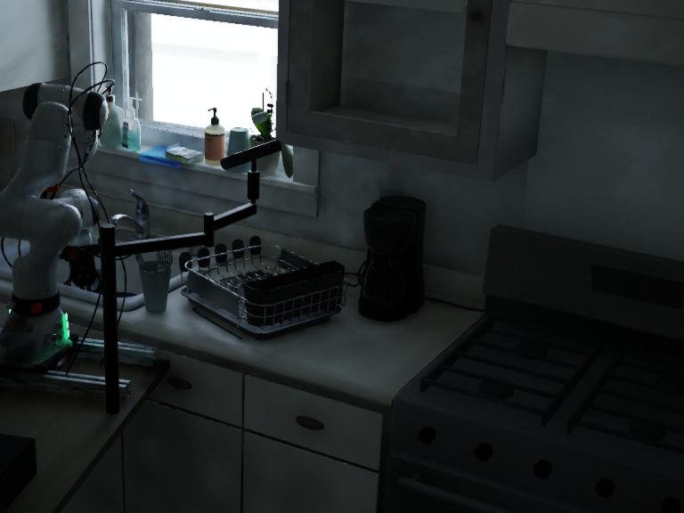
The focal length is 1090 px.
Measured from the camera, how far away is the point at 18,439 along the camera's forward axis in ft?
7.52

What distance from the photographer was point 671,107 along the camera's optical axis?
2.72 metres

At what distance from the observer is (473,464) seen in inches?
98.72

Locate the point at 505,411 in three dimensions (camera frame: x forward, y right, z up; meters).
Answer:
(2.511, 0.377, -0.358)

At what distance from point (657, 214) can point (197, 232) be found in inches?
58.01

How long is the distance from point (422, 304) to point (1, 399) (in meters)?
1.17

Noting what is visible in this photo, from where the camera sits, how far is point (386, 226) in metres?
2.89

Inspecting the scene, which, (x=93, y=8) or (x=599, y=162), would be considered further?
(x=93, y=8)

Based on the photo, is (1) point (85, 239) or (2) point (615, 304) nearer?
(2) point (615, 304)

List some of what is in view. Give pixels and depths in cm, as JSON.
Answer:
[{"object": "dish rack", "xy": [202, 285], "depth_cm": 292.9}, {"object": "window sash", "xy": [121, 91], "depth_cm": 362.3}, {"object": "coffee maker", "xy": [384, 218], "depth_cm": 290.2}, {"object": "blue cloth", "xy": [150, 157], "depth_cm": 348.6}, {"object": "cutlery caddy", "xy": [311, 284], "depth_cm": 285.1}]

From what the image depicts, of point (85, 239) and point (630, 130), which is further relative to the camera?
point (85, 239)

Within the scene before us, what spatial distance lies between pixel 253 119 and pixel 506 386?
1162 mm

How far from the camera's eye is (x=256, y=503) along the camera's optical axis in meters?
2.90

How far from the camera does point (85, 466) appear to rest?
7.788 ft

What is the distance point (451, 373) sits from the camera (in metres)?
2.69

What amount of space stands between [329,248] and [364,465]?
826 millimetres

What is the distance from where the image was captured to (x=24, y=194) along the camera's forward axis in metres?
2.69

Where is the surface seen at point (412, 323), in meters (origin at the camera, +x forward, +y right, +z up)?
(2.988, 0.194, -0.185)
